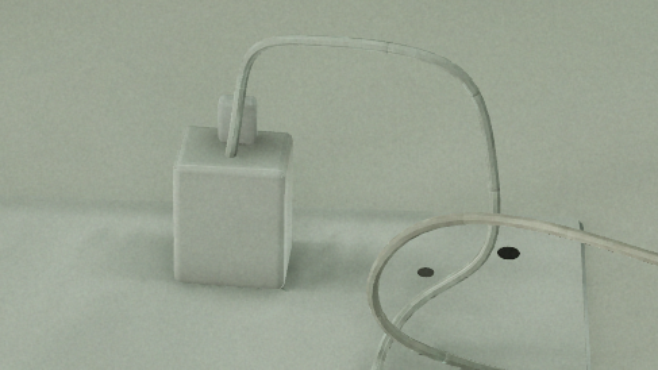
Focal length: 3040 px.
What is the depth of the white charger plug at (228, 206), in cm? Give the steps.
True span: about 4.4 cm
Edge pixels: (173, 206), (291, 208)
Span in pixels = sqrt((291 - 173)^2 + (208 - 206)^2) = 118 px
Depth = focal length * true span / span in pixels = 3040 * 4.4 / 118 = 113.4 cm
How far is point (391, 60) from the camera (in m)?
1.254
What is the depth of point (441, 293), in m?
1.114
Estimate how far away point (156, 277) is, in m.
1.115
